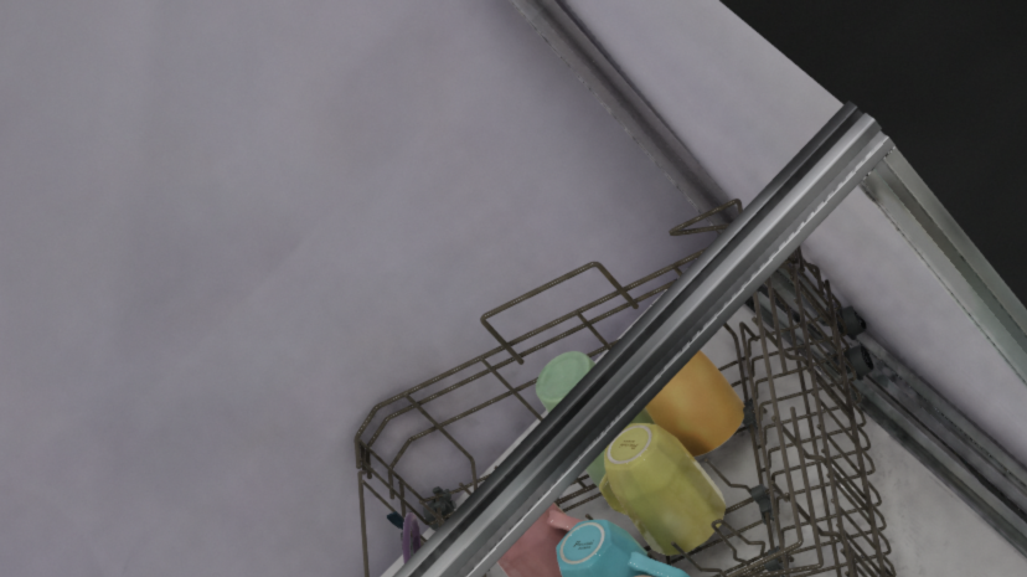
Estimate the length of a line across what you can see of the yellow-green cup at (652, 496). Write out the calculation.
Real size: about 8.4 cm
Endpoints: (630, 519), (693, 456)
Size in the image = sqrt((693 - 630)^2 + (519 - 456)^2) = 89 px
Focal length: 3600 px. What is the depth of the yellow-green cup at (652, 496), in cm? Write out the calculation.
Depth = focal length * real size / size in the image = 3600 * 8.4 / 89 = 339.8 cm
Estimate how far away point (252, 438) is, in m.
3.493
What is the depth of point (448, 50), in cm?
337.6
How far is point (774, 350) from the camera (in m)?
3.532
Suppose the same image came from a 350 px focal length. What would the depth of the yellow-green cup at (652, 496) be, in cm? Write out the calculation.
Depth = focal length * real size / size in the image = 350 * 8.4 / 89 = 33.0 cm
